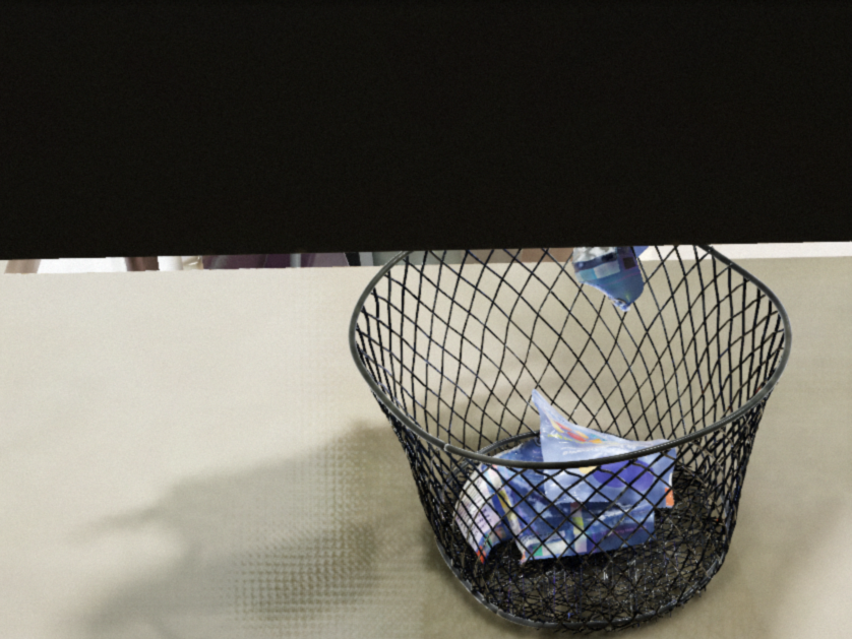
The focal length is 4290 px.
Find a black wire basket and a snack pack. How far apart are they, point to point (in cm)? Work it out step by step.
Black wire basket: at (381, 396), depth ~ 183.6 cm
Snack pack: at (620, 279), depth ~ 181.1 cm
Offset across the image ~ 11.1 cm
Depth offset = 183.6 - 181.1 = 2.5 cm
Total distance = sqrt(offset across the image**2 + depth offset**2) = sqrt(11.1**2 + 2.5**2) = 11.4 cm
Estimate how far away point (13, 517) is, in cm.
198.1
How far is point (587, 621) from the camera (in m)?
1.846
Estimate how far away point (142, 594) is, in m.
1.921
